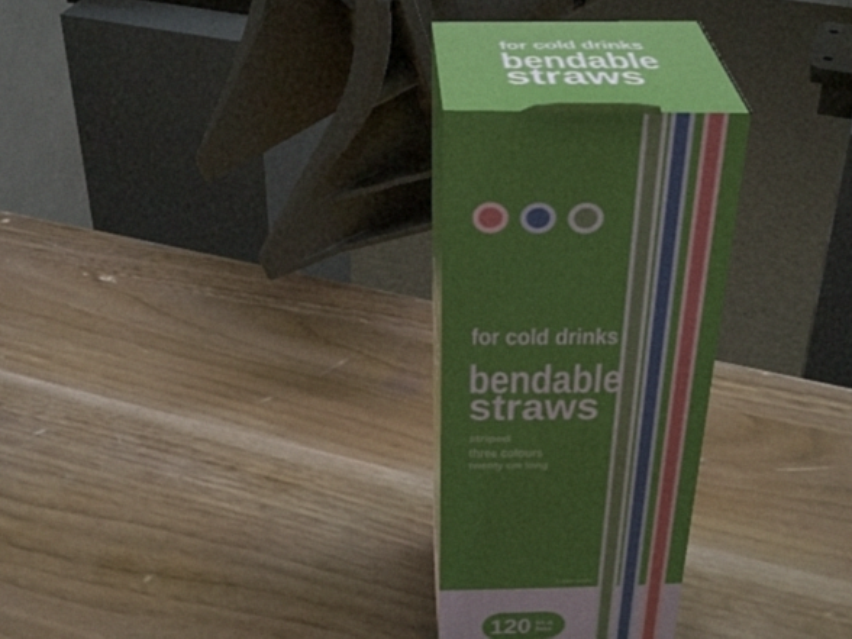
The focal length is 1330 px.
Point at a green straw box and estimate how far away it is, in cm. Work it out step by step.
Pixel: (551, 475)
Opposite edges: (433, 329), (718, 329)
Size in pixels = 718 - 433 = 285 px
Physical size: about 7.6 cm
Depth = focal length * physical size / size in pixels = 1330 * 7.6 / 285 = 35.5 cm
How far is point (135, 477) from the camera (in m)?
0.498
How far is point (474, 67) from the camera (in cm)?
34.0
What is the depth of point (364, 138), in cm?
47.2
